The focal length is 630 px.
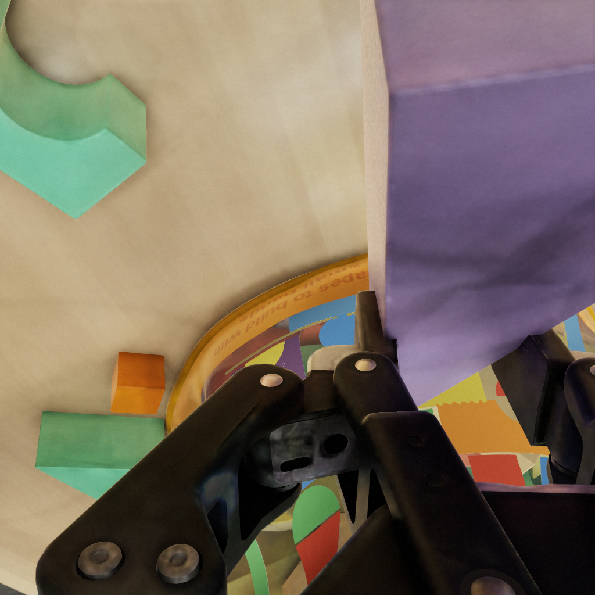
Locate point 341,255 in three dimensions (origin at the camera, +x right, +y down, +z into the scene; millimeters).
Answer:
(22, -21, 317)

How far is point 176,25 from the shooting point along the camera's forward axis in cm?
22.0

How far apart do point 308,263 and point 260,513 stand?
0.208m

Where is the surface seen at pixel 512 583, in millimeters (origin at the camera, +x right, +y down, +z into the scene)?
(24, 32, 71)

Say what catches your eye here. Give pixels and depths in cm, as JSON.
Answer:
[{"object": "tiny orange cube", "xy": [140, 377], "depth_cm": 33.6}]

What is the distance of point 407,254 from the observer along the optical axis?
10.5cm

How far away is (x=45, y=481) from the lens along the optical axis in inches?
16.96

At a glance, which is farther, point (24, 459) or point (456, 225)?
point (24, 459)

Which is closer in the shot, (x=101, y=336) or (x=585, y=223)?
(x=585, y=223)

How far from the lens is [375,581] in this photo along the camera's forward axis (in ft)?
0.259

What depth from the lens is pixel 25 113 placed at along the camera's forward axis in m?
0.204

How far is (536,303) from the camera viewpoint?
0.410 ft

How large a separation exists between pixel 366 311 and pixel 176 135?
138mm

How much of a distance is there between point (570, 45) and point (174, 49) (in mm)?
182

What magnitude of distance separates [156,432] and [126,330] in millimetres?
88

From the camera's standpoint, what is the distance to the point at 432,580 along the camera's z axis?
0.237 feet

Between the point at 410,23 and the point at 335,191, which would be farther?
the point at 335,191

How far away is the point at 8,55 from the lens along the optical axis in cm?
20.9
